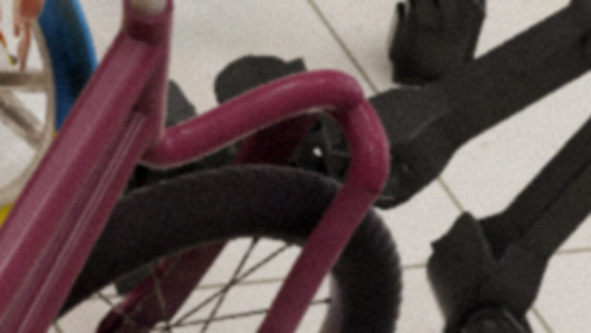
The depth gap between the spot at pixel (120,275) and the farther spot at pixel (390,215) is 0.71 m.
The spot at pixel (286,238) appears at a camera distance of 3.70 m.
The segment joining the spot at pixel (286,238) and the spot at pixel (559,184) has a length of 0.37 m.
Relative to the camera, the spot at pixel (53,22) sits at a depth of 4.03 m.
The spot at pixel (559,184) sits 4.01 m from the camera.
